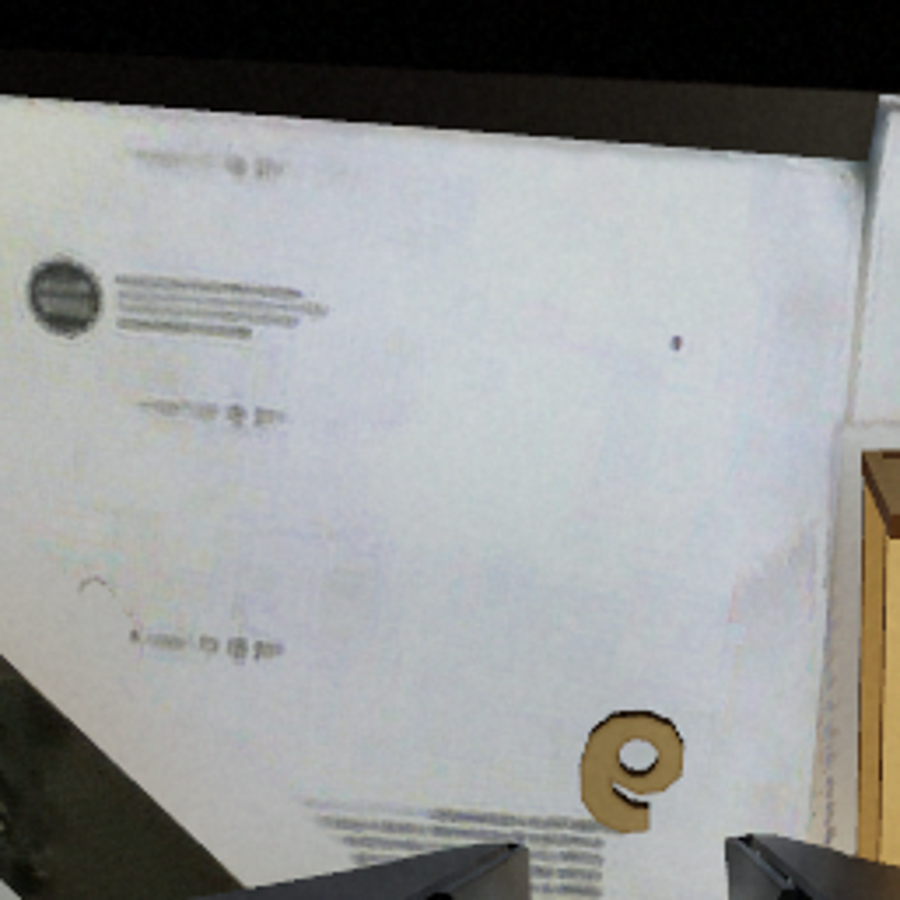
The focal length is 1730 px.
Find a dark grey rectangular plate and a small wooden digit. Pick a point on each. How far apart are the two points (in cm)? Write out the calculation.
Dark grey rectangular plate: at (71, 789), depth: about 23.1 cm
Small wooden digit: at (597, 789), depth: about 22.9 cm
Gap in the image plane: about 7.0 cm
Depth gap = 23.1 - 22.9 = 0.2 cm
Total distance = sqrt(gap in the image plane^2 + depth gap^2) = sqrt(7.0^2 + 0.2^2) = 7.0 cm
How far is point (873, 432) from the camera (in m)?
0.218
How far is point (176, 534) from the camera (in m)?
0.222
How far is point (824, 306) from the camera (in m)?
0.214
